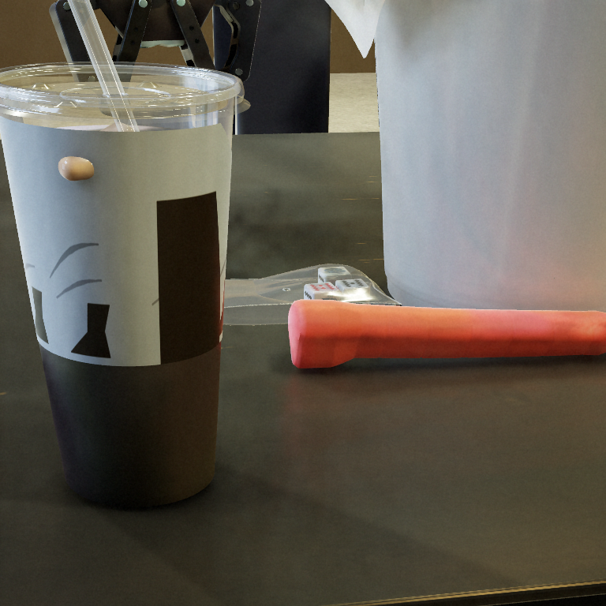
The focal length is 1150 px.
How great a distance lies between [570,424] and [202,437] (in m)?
0.176

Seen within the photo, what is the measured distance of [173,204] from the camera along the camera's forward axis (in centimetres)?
39.1

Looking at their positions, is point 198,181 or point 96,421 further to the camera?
point 96,421

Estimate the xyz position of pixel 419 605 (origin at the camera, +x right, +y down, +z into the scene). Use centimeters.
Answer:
(3.9, 10.1, 38.4)

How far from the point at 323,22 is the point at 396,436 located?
2.715 ft

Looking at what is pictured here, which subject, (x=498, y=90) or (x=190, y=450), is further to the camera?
(x=498, y=90)

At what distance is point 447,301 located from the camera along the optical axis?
62.1 cm

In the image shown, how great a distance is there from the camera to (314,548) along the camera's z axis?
413mm

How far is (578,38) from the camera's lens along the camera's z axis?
54.5cm

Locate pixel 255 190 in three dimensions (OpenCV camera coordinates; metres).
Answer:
(-0.038, -0.089, 0.910)

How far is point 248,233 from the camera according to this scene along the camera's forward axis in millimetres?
793

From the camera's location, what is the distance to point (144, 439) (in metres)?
0.423

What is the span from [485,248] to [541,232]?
3.0 cm

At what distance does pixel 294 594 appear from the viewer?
0.385 meters

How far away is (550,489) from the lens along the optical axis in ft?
1.500

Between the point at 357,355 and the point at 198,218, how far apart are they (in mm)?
186

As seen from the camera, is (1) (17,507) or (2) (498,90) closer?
(1) (17,507)

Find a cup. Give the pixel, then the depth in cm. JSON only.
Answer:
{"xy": [94, 232], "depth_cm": 38.9}
